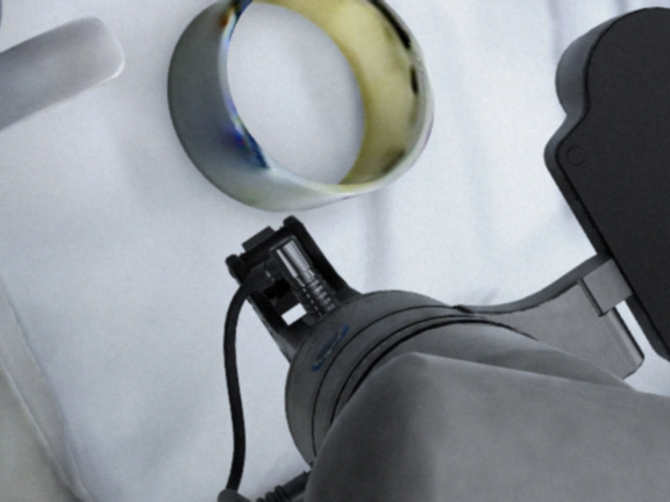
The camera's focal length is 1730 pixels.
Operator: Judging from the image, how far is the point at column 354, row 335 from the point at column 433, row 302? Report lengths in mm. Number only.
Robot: 28
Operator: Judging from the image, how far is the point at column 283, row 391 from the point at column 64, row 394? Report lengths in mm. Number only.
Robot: 92
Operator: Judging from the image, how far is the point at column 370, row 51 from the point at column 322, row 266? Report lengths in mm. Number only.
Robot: 222
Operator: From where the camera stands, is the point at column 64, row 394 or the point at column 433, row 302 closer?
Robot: point at column 433, row 302
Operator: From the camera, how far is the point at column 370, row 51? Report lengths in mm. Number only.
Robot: 729
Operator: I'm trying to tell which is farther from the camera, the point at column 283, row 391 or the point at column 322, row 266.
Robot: point at column 283, row 391
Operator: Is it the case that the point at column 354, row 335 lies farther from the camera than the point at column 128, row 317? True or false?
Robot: false
